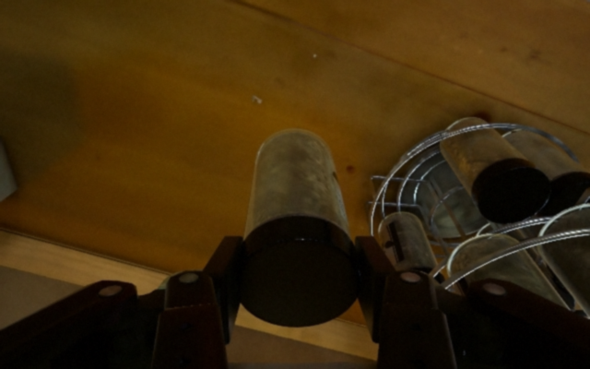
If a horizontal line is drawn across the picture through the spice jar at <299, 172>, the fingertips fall below it.
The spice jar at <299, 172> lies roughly 34 mm from the fingertips.
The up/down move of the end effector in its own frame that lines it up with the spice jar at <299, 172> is 31 mm up.
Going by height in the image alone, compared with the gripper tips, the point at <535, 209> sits higher.
